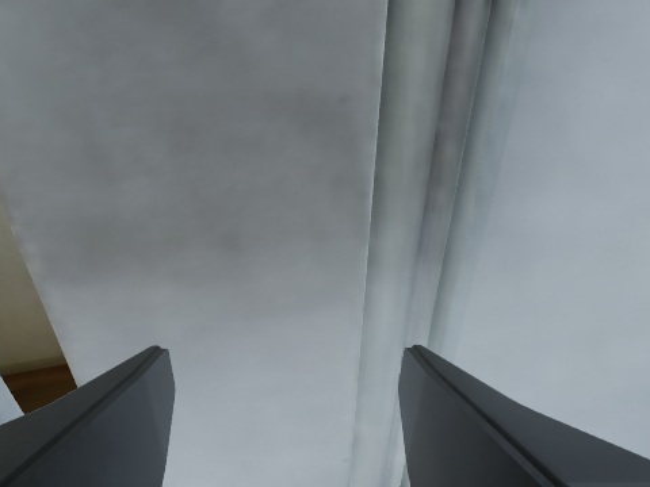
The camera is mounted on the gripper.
I'm trying to figure out if the surface at [482, 12] or the surface at [206, 27] is closer to the camera. Which?
Answer: the surface at [206, 27]
I'm trying to figure out if the surface at [94, 420] or the surface at [569, 260] is closer to the camera. Which?
Answer: the surface at [94, 420]
I'm trying to figure out if the surface at [331, 279] or the surface at [539, 39] is closer to the camera. Which?
Answer: the surface at [539, 39]
How far off is the surface at [410, 184] from whoever took this picture? A rough figure will do.
Answer: 16 cm
Tell me the distance between the surface at [539, 39] and the surface at [206, 27]. A rough figure will do.
Answer: 6 cm
